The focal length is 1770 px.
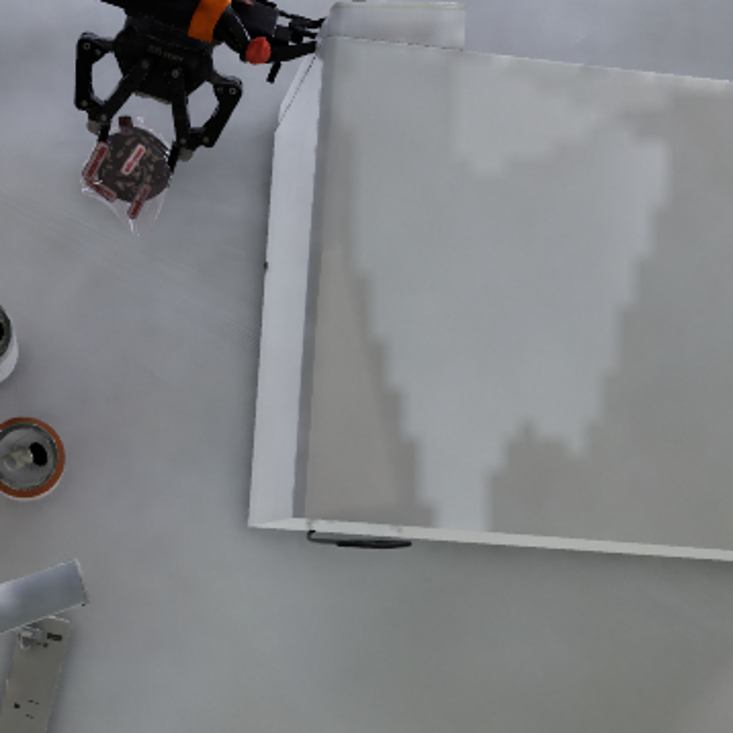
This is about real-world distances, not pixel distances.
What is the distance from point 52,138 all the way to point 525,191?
0.470 metres

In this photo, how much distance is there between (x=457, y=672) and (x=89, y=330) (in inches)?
17.53

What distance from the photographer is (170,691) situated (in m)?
1.525

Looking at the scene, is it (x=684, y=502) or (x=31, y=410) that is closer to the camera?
(x=684, y=502)

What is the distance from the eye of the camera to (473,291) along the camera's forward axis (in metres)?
1.289

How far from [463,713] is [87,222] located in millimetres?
548

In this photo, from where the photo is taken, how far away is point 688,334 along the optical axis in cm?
131.4

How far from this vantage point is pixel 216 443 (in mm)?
1555

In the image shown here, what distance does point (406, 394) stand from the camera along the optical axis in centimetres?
127.2

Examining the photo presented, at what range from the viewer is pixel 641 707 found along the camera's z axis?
1599 mm

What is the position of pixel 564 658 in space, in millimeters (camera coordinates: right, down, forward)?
(179, 263, 1591)

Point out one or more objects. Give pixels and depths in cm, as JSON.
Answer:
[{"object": "orange soda can", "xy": [11, 469], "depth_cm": 140.4}]

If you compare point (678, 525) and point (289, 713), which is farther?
point (289, 713)

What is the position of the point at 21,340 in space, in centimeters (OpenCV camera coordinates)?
(-29.9, -2.2, 153.4)

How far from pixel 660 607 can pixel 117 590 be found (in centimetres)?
49.2

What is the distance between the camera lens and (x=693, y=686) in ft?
5.280

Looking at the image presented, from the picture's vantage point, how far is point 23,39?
1561 millimetres
